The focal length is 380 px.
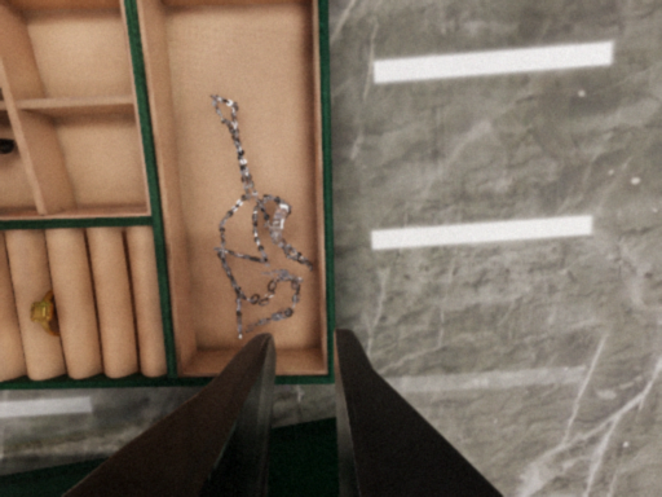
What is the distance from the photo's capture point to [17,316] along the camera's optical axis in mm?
158

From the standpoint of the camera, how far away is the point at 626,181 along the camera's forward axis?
0.164 m

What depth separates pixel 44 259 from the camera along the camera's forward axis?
0.153 metres

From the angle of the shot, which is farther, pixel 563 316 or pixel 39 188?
pixel 563 316

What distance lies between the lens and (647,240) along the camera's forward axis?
16.8 centimetres

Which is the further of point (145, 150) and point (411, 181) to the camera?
point (411, 181)

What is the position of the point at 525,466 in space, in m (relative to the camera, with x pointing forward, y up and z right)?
(0.189, -0.107, 0.096)

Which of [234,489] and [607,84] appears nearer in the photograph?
[234,489]

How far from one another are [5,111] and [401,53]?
153 millimetres

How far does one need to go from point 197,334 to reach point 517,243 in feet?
0.489

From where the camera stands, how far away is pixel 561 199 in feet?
0.542

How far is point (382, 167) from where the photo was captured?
163 mm

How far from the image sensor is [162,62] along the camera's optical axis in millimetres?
147

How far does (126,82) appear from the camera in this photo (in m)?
0.156

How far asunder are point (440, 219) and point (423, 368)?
7.0cm

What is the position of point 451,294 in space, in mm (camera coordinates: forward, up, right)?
(173, -21, 55)

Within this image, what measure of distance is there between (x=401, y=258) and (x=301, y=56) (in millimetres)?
93
